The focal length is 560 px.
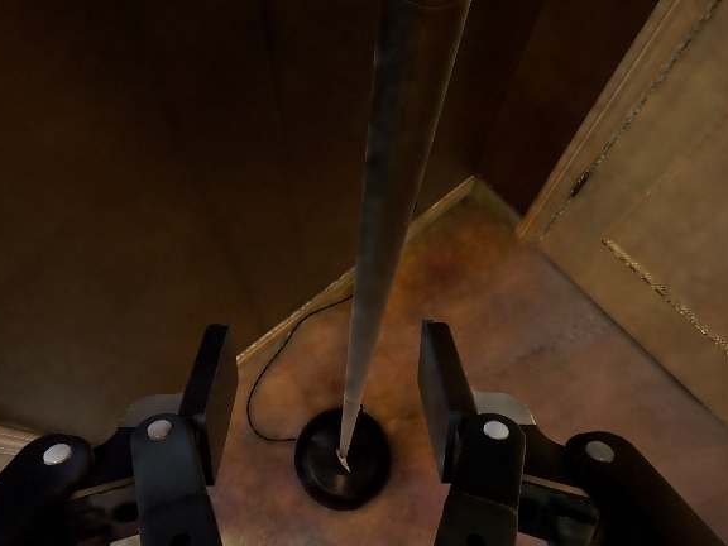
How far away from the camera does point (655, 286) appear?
126.7cm

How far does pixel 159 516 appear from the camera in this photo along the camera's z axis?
88 millimetres

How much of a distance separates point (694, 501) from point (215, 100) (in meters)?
1.338

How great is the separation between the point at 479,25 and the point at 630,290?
2.423ft

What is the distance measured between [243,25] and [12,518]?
1.837ft

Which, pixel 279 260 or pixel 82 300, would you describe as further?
pixel 279 260

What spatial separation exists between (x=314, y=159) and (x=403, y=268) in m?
0.673

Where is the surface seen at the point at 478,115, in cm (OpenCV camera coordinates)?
(24.4, -33.7, 122.5)

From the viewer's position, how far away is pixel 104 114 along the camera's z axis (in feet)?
1.717

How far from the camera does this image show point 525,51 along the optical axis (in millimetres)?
1129

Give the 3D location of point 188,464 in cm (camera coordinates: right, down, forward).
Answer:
(-3.3, 3.6, 10.3)

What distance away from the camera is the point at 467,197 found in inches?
62.54

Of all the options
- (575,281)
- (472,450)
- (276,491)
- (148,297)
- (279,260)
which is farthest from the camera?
(575,281)

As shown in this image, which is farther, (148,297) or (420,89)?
(148,297)

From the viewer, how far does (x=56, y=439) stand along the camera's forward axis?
107mm

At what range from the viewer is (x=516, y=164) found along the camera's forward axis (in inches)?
54.18

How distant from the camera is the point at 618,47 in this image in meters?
0.964
